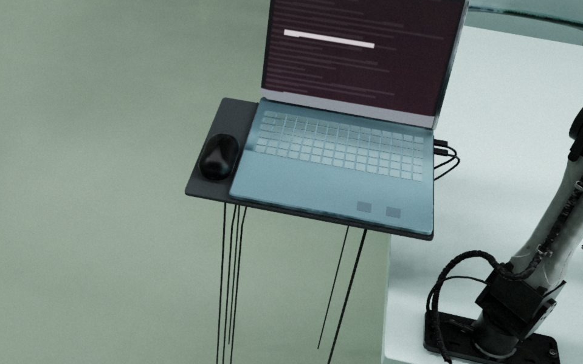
In this picture, how far from the camera is the laptop at x=366, y=101 (cm)? 103.4 centimeters.
Measure the straight-line distance from the black mouse at x=223, y=159 to the laptop at x=366, y=101. [cm] 28.5 centimeters.
What's the z-distance of the black mouse at x=223, y=159 from the camera (cm)? 91.9 centimeters.
